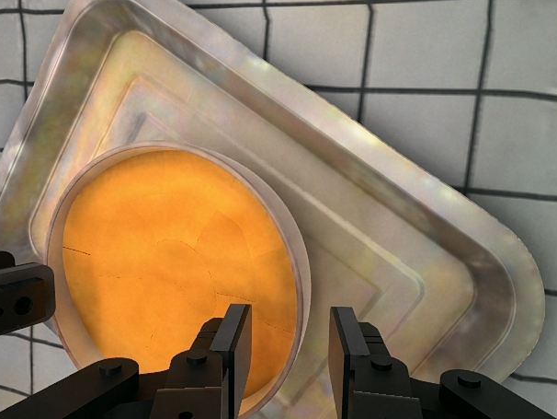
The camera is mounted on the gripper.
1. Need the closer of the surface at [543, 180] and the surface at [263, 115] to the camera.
The surface at [543, 180].
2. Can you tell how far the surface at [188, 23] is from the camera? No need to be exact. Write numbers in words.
Eight inches.
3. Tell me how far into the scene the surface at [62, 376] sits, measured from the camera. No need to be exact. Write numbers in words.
Eleven inches.
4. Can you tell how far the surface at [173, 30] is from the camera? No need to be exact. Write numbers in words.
Eight inches.
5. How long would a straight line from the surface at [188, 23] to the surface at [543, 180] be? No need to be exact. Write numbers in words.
Six inches.
